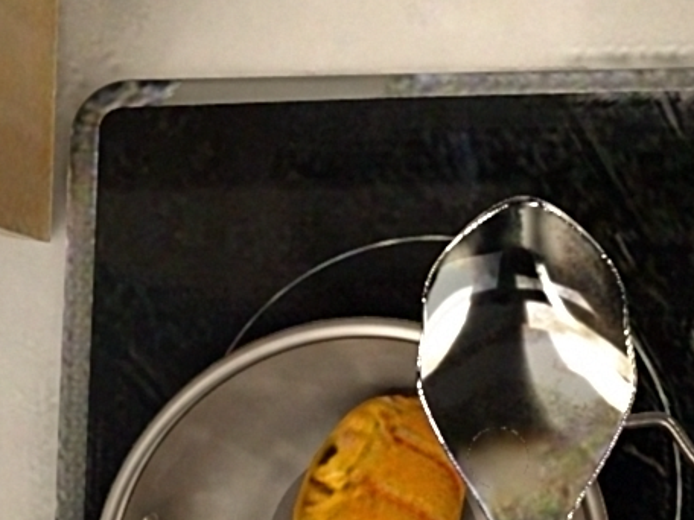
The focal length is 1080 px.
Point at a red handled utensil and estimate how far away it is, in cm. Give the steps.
Pixel: (539, 365)
Edges: (418, 394), (634, 394)
Size in the image = 634 - 418 = 216 px
True size ≈ 3.1 cm
Depth = focal length · true size / size in the image = 1080 · 3.1 / 216 = 15.5 cm
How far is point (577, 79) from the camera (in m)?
0.244
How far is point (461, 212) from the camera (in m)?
0.242
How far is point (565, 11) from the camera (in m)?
0.251
